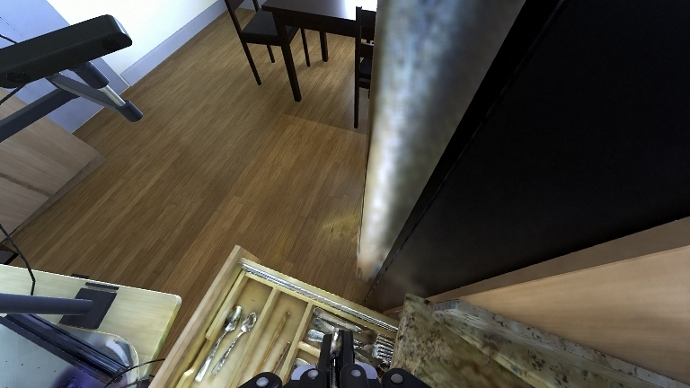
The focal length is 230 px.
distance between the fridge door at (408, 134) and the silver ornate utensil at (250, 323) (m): 0.61
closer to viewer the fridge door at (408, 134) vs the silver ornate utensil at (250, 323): fridge door
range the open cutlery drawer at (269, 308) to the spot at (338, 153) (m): 1.41
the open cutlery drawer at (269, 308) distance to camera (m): 0.56
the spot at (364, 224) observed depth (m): 0.31
